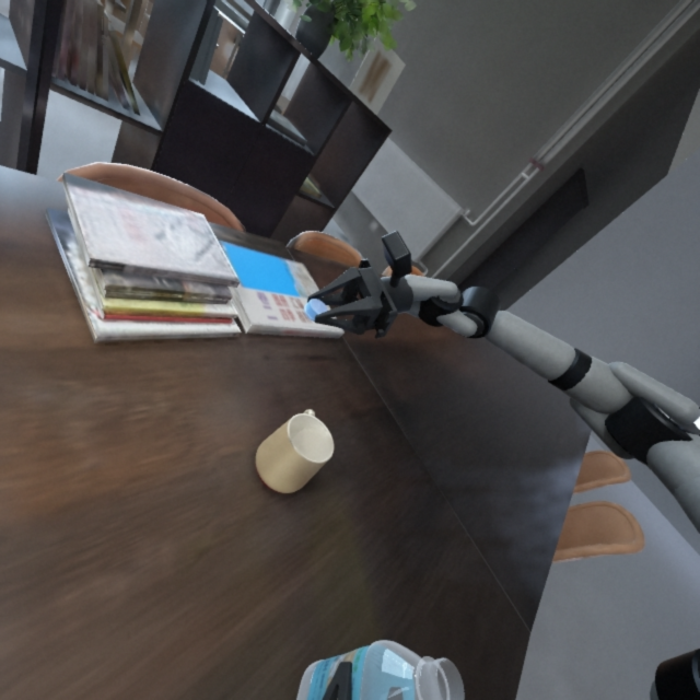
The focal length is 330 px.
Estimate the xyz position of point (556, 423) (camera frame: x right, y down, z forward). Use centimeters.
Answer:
(105.1, 37.6, 169.4)

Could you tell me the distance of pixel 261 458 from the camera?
0.484 m

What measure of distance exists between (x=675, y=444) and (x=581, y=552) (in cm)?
107.3

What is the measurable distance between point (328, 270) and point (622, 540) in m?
1.533

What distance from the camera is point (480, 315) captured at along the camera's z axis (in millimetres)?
485

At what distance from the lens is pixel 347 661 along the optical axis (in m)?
0.277

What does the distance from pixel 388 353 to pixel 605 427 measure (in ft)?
2.013

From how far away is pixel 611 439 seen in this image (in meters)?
0.479

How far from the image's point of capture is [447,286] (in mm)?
476

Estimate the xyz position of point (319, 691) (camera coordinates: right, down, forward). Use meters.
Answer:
(-0.025, 0.288, 0.280)

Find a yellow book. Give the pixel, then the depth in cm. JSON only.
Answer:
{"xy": [117, 304], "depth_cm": 49.6}

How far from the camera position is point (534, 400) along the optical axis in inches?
67.85

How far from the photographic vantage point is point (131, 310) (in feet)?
1.681

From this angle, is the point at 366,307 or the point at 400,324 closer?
the point at 366,307

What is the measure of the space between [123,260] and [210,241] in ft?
0.695

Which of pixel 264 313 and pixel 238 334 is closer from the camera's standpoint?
pixel 238 334

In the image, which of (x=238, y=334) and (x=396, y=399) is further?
(x=396, y=399)

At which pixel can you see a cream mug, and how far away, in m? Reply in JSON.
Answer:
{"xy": [282, 470], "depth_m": 0.465}

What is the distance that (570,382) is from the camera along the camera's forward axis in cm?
47.9
